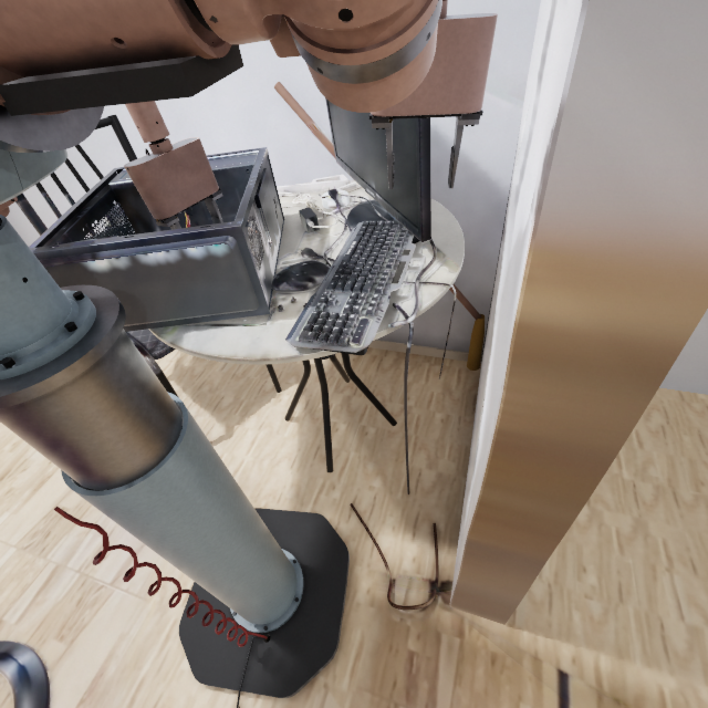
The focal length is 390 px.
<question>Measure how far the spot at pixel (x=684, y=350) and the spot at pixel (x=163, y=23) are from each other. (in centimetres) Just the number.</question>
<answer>171.6</answer>
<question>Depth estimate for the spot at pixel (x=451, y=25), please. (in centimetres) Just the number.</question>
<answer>44.3</answer>
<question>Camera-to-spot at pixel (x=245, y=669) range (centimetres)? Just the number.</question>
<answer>97.4</answer>
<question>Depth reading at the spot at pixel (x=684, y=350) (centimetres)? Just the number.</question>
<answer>135.8</answer>
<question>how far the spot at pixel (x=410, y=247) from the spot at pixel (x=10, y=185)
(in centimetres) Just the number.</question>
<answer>70.5</answer>
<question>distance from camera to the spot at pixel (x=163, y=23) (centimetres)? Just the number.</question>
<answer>18.3</answer>
